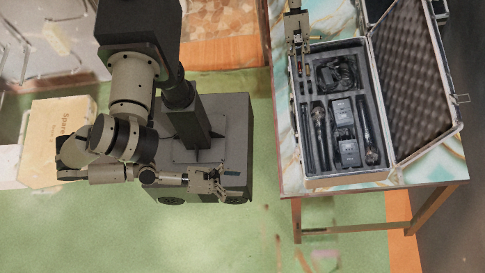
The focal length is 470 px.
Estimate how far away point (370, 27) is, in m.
1.618
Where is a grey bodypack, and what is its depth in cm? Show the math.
Location: (345, 111)
Edges: (339, 100), (345, 125)
Apparent size = sqrt((345 - 339)^2 + (125 - 100)^2) = 26 px
Actual size: about 9.2 cm
Depth = focal length * actual size / apparent size = 470 * 9.2 / 26 = 166.3 cm
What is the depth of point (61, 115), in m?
2.610
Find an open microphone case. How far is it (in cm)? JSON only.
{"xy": [420, 81], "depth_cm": 137.0}
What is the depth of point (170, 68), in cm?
146.7
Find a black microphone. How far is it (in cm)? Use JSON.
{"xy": [373, 159], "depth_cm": 153.0}
